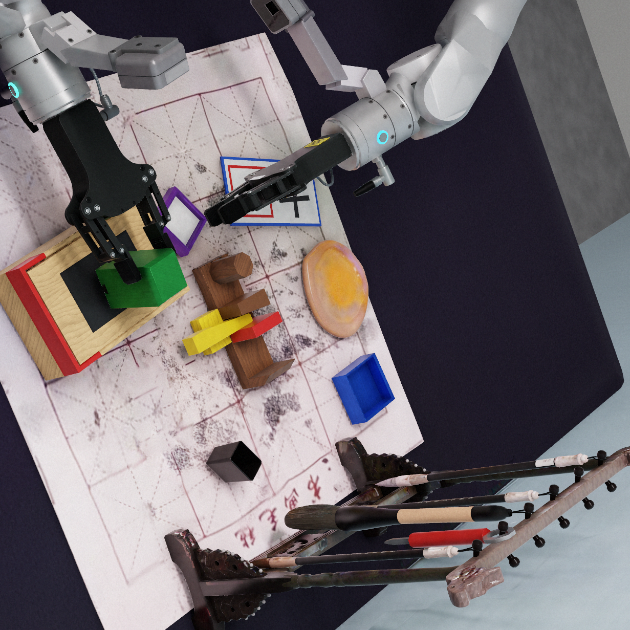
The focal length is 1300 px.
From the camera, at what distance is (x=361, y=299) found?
1.47 m

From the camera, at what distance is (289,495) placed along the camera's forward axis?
1.35m

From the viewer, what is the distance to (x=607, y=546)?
1333mm

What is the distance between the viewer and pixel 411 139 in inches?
63.15

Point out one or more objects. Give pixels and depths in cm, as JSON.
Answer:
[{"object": "yellow block", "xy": [213, 337], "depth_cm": 127.4}, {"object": "dark wooden brush rack", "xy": [231, 593], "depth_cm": 119.0}, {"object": "thin black brush", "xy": [430, 504], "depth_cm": 120.3}, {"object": "large thick brush", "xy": [365, 520], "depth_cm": 119.6}, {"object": "green block", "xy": [159, 266], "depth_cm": 110.9}, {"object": "tray", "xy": [372, 390], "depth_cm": 146.1}]

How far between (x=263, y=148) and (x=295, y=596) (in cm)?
47.8

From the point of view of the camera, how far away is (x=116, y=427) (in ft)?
3.98

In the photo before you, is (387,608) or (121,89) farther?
(387,608)

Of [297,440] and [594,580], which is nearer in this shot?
[594,580]

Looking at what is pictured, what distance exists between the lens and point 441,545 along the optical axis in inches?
43.03

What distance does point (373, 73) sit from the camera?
1.28 meters

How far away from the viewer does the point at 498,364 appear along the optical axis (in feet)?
5.42

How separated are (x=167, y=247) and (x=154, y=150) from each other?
0.20 m

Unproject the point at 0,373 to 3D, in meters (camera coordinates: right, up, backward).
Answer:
(-0.274, -0.051, -1.135)

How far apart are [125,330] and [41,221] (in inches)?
5.07

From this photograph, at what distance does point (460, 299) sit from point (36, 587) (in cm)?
69.8

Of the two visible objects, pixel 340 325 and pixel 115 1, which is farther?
pixel 340 325

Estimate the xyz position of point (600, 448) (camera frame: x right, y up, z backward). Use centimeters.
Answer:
(36.1, -16.9, -164.4)
